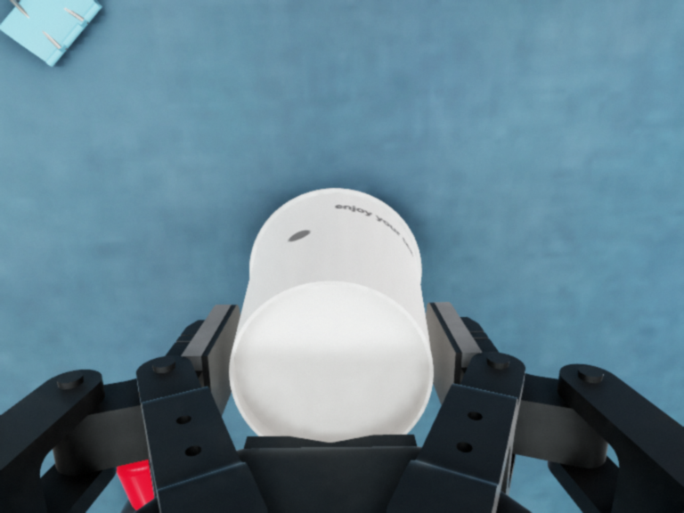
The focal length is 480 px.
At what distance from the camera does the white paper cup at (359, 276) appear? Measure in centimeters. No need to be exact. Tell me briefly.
The white paper cup at (359, 276) sits about 12cm away.
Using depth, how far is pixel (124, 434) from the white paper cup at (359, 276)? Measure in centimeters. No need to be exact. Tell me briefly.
They're about 6cm apart.
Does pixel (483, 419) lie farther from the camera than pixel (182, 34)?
Nope.
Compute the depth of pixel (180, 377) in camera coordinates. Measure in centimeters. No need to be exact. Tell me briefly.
Its depth is about 11cm.
